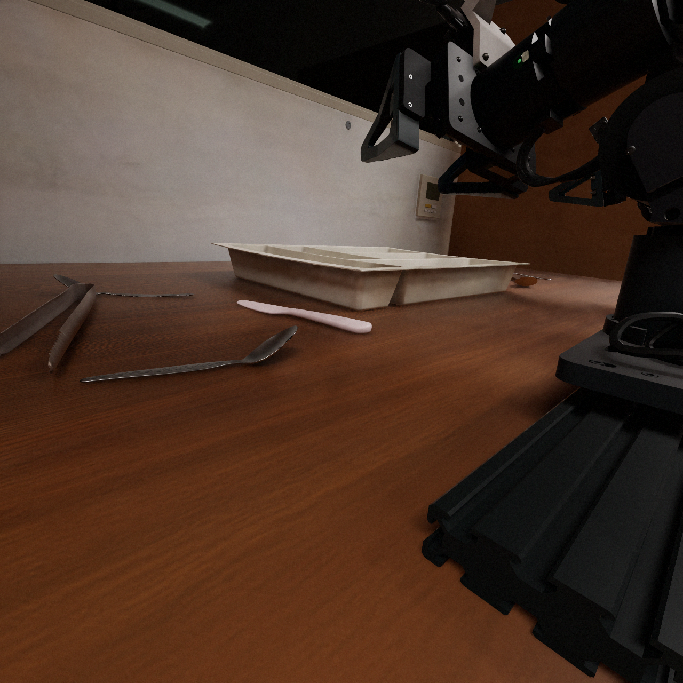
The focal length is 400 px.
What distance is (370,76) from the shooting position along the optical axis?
1.07 metres

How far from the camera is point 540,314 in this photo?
0.53 metres

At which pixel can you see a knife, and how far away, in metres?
(339, 324), 0.371 metres

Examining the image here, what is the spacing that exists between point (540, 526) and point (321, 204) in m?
0.98

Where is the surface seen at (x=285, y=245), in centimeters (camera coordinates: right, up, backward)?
(-10.0, 17.0, -70.6)

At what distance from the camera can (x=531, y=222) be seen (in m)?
1.26

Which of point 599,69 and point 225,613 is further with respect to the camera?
point 599,69

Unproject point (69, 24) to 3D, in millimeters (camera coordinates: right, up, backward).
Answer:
(-400, 465, -584)

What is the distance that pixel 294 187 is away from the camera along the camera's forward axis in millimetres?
931

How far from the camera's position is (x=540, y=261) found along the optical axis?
1.26 m

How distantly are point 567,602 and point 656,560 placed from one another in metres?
0.04

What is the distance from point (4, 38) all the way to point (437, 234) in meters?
1.17

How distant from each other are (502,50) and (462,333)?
0.23m

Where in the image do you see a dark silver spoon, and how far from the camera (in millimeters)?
(278, 338), 284 millimeters

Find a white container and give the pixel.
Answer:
(366,284)

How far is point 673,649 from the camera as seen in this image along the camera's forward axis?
7.9 cm

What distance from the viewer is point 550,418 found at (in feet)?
0.58

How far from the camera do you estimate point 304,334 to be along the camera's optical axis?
1.148 feet

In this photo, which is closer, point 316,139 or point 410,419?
point 410,419

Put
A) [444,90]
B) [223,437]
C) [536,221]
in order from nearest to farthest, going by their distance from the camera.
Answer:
1. [223,437]
2. [444,90]
3. [536,221]
